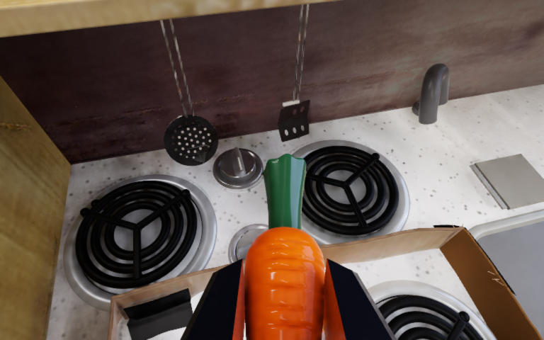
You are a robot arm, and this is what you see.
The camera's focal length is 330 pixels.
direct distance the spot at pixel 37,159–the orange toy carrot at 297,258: 29.1 cm
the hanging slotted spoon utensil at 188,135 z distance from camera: 30.1 cm
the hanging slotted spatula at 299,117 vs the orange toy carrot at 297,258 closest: the orange toy carrot
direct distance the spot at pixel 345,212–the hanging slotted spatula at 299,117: 10.5 cm
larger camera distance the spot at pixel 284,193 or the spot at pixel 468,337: the spot at pixel 468,337
